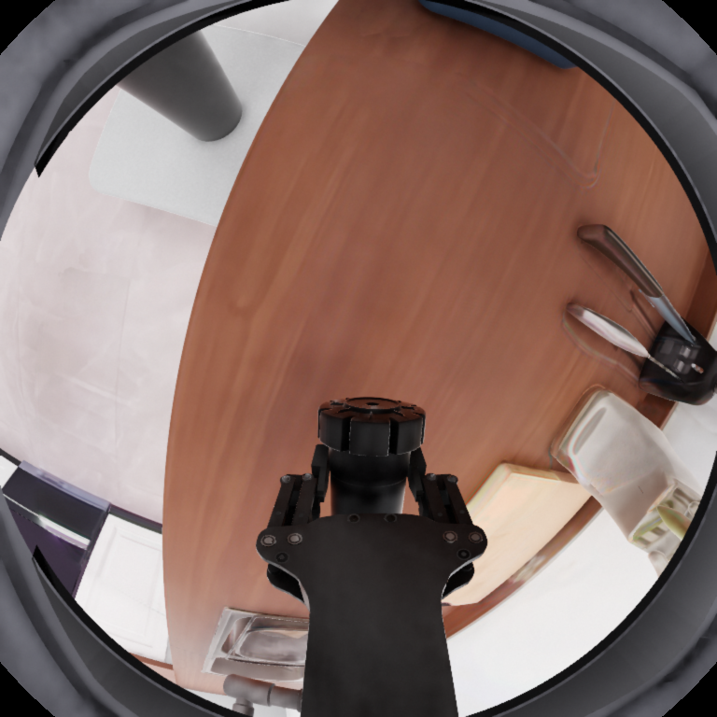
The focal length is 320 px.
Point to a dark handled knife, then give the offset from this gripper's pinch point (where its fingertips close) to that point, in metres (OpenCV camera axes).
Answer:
(598, 235), offset (0.199, -0.161, 0.031)

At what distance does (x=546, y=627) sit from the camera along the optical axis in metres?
0.354

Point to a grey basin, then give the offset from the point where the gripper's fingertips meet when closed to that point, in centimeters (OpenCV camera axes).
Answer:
(276, 649), offset (-22.3, 71.9, 42.0)

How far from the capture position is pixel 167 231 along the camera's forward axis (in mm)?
808

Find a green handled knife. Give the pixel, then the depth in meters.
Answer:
[679, 529], 0.117 meters

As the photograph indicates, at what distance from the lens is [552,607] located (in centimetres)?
36.9

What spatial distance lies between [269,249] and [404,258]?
9.5cm

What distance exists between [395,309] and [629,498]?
0.953ft

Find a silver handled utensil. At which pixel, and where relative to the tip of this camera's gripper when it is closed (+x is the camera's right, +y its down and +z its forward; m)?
(583,314), offset (0.198, -0.096, 0.064)

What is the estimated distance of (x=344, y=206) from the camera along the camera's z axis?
0.202m

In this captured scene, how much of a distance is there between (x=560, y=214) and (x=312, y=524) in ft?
0.967

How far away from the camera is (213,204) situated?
1.959 ft

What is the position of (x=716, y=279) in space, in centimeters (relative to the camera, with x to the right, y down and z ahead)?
(53.9, -11.9, 25.9)

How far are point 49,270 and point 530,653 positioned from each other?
1688 mm

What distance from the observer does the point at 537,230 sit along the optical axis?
0.229m

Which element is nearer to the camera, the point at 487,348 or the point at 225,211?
the point at 225,211

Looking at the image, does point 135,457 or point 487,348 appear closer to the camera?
point 487,348

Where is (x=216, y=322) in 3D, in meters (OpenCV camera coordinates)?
(-0.104, -0.026, 0.220)

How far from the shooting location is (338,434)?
144 millimetres

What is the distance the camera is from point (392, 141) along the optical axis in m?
0.187

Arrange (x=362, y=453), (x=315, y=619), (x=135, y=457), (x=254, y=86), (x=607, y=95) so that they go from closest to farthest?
(x=315, y=619) < (x=362, y=453) < (x=607, y=95) < (x=254, y=86) < (x=135, y=457)
